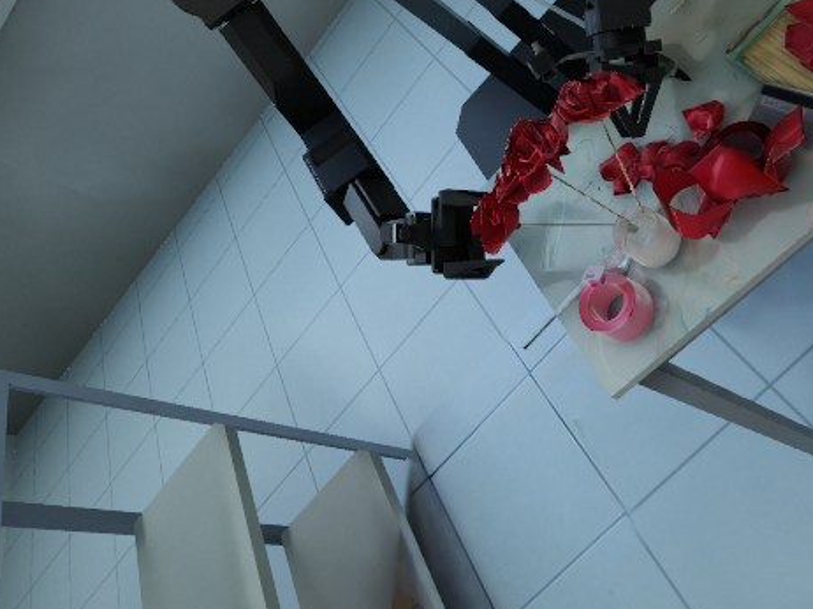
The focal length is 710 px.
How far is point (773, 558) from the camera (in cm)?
126.5
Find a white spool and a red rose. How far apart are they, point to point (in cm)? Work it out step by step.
White spool: at (646, 243), depth: about 80.5 cm
Red rose: at (497, 222), depth: about 73.8 cm
Difference across the image: about 18.2 cm
Depth difference = 80.5 - 73.8 = 6.7 cm
Distance = sqrt(difference across the image^2 + depth difference^2) = sqrt(18.2^2 + 6.7^2) = 19.4 cm
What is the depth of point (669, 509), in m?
1.424
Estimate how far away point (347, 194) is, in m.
1.133
